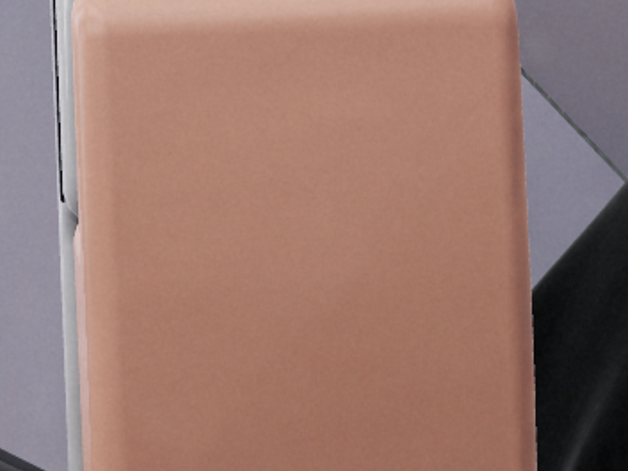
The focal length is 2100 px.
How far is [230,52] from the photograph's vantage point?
110 millimetres

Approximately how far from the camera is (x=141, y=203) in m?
0.109

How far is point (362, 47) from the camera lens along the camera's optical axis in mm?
111

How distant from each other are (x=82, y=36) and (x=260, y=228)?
0.045ft

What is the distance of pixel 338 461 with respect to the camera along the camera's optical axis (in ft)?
0.363

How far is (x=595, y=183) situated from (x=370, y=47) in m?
0.746

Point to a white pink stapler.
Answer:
(296, 38)

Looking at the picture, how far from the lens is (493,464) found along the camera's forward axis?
11.2 cm

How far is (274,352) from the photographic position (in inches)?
4.32

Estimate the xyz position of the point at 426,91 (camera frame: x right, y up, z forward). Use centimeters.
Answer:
(0.6, 0.8, 11.1)

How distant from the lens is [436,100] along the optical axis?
0.365 ft

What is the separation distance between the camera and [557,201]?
83.8 centimetres

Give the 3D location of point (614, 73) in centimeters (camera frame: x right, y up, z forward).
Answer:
(11.6, 6.2, 81.5)
